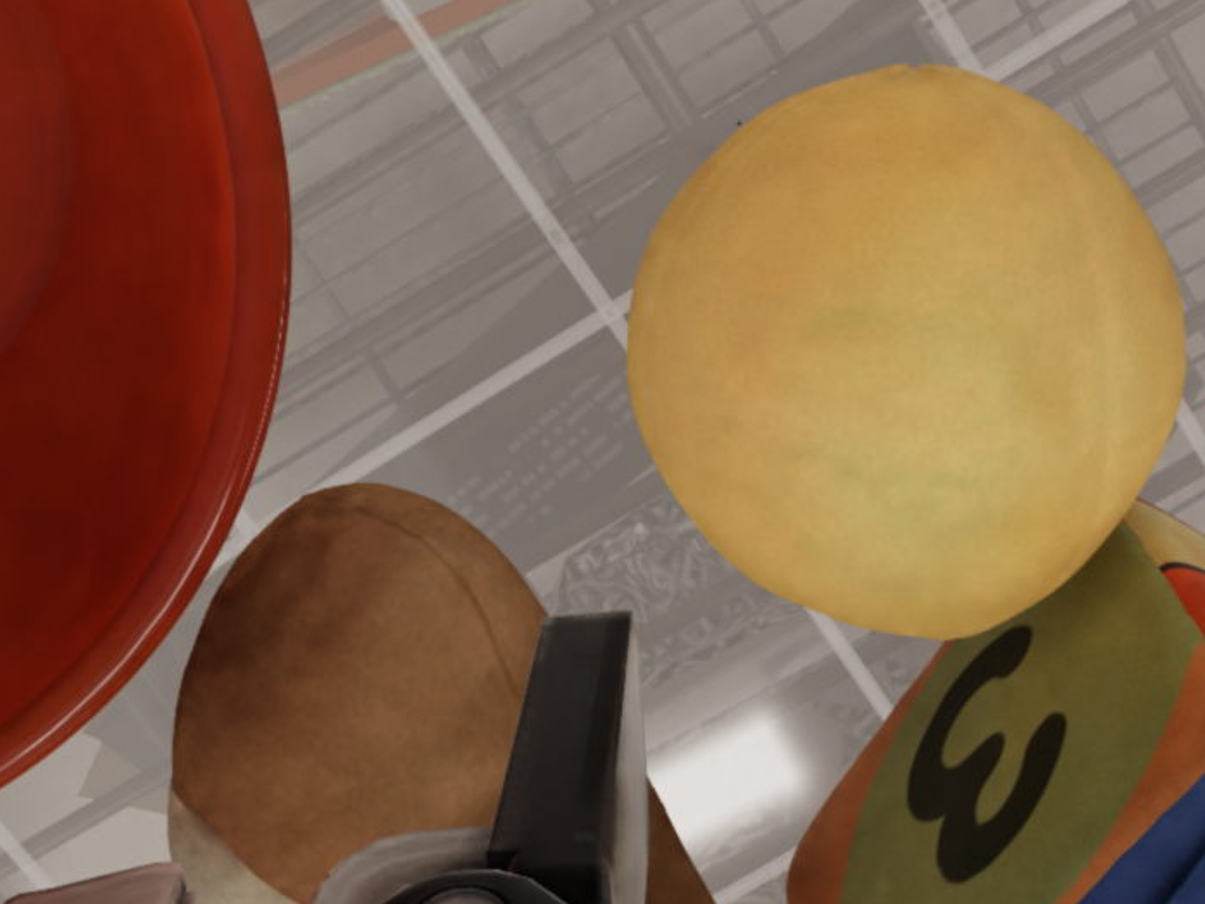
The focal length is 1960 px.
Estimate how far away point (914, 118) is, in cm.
21.7
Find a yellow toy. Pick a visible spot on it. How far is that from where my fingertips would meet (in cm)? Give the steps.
Where the fingertips would meet: pixel (1157, 622), depth ≈ 16.5 cm
Yellow toy: pixel (809, 376), depth ≈ 20.7 cm
Ahead = object depth − fingertip depth = 20.7 − 16.5 = 4.2 cm
Right of the fingertips ≈ -2.7 cm
Down from the fingertips ≈ -1.8 cm
Distance = √(ahead² + right² + down²) = √(4.2² + (-2.7)² + (-1.8)²) = 5.3 cm
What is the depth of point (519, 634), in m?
0.242
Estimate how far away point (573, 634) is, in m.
0.146
